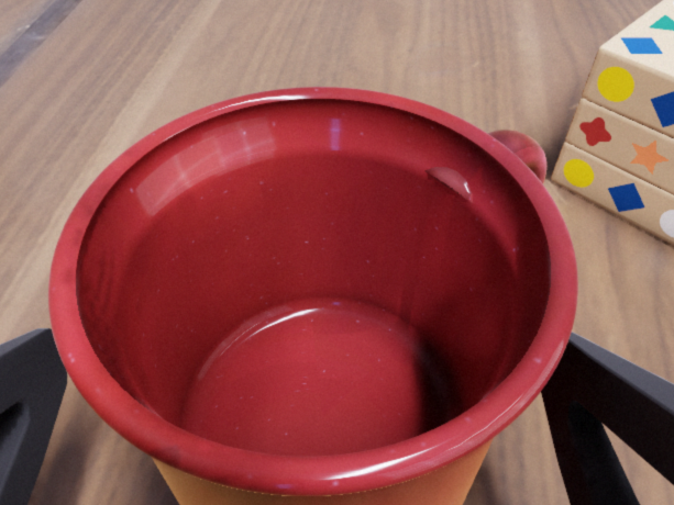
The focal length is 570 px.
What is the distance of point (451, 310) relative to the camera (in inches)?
5.74

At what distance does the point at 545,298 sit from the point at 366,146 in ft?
0.181

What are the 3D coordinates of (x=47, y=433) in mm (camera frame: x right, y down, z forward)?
(-57, 35, 111)

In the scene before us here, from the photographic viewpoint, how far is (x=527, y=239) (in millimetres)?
108

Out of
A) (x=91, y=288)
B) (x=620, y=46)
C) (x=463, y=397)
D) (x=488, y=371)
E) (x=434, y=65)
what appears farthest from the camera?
(x=434, y=65)

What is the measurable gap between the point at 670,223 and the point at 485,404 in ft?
0.513

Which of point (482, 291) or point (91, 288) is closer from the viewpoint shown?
point (91, 288)

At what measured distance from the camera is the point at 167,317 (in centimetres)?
13.4

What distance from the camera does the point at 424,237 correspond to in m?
0.140

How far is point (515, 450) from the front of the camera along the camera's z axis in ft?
0.504

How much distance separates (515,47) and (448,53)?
0.035 metres

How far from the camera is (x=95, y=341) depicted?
0.093m

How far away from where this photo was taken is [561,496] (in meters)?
0.146

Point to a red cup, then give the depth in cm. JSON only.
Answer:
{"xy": [286, 372], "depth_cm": 16.4}

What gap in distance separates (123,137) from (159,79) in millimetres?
45

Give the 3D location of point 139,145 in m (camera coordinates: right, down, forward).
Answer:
(-0.039, -0.021, 0.113)

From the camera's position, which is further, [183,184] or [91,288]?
[183,184]

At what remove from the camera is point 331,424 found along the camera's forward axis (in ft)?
0.503
